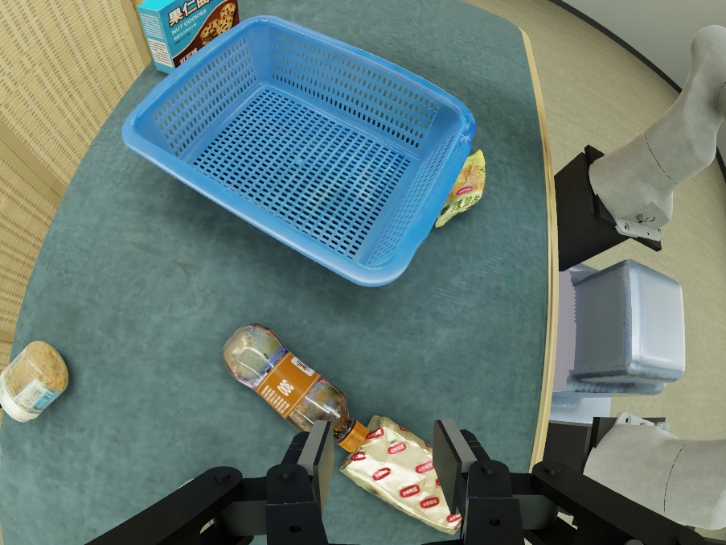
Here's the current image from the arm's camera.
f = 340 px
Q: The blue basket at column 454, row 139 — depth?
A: 14.0 inches
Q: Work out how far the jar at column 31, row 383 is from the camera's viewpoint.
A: 9.0 inches
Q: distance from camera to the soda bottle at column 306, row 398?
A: 11.5 inches
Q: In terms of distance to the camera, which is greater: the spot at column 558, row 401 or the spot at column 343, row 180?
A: The spot at column 558, row 401
